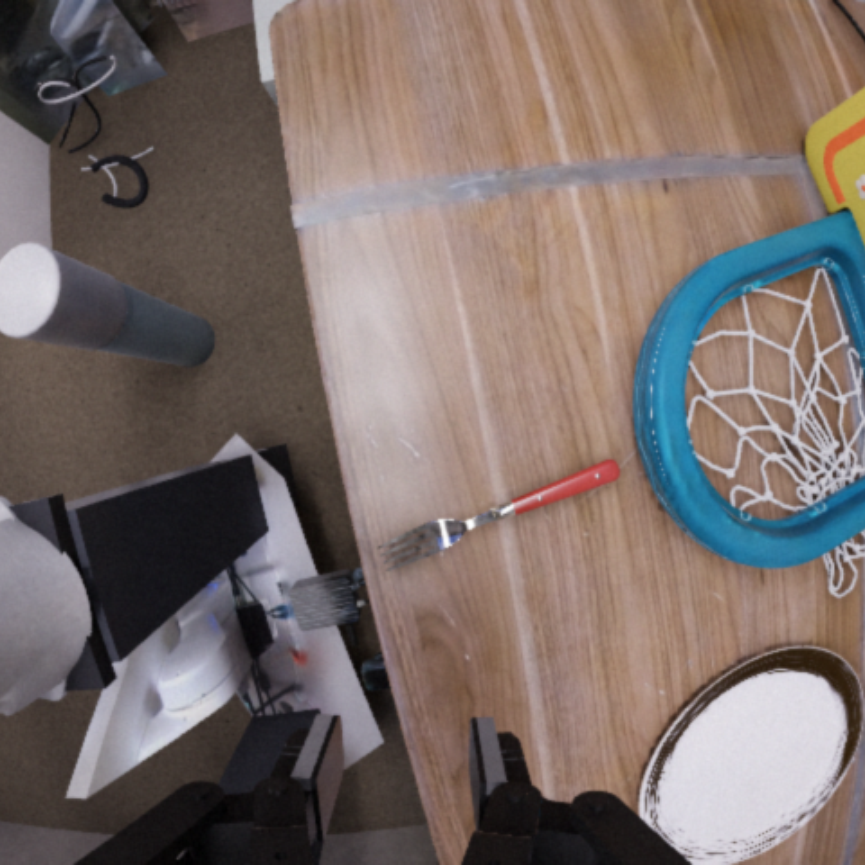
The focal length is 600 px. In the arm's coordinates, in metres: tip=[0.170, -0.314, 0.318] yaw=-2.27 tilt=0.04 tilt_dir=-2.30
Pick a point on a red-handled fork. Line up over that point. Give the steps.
Red-handled fork: at (442, 530)
Where the gripper would land: (411, 541)
Error right in the image ≈ 0.024 m
Error up in the image ≈ 0.007 m
Image right, in the arm's axes = (cos(yaw), sin(yaw)) = (cos(-2.27), sin(-2.27)) = (-0.644, -0.765)
Image up, in the arm's axes = (-sin(yaw), cos(yaw)) = (0.765, -0.644)
Move = error right × image right + error up × image up = 0.024 × (-0.644, -0.765) + 0.007 × (0.765, -0.644) = (-0.010, -0.023) m
New position = tip + move = (0.170, -0.314) + (-0.010, -0.023) = (0.160, -0.337) m
Distance to move = √((-0.010)² + (-0.023)²) = 0.025 m
Lined up before the move (within 0.02 m)? 0.025 ≥ 0.02, so no
